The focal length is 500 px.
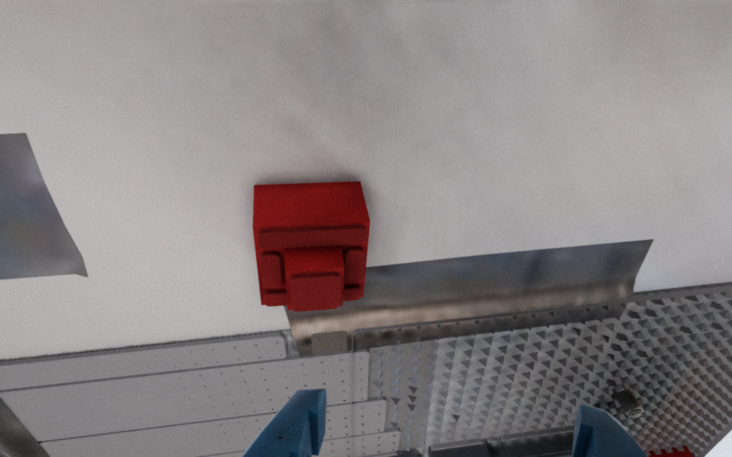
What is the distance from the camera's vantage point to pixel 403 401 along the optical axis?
0.240 m

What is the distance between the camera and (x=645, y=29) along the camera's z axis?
0.441 ft

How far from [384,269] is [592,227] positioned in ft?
0.256

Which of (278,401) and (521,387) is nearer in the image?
(278,401)

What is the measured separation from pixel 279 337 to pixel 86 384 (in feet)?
0.253

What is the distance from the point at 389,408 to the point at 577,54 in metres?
0.178

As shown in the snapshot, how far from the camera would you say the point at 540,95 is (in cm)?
14.3

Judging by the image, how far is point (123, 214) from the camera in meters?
0.148

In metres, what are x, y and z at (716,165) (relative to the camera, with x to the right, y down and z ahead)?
(0.120, -0.022, 0.171)

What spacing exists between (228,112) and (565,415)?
244 millimetres

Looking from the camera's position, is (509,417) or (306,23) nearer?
(306,23)

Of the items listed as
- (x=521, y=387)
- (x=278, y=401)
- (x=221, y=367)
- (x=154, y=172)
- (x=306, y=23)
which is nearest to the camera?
(x=306, y=23)

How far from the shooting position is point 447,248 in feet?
0.584

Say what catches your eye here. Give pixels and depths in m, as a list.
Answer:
- red block [297,238]: 0.136 m

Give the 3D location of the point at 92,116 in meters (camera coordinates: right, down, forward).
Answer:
(-0.070, -0.029, 0.127)

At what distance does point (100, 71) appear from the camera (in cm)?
12.0

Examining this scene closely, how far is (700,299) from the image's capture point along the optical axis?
0.722 feet

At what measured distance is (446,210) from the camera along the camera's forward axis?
0.545 feet
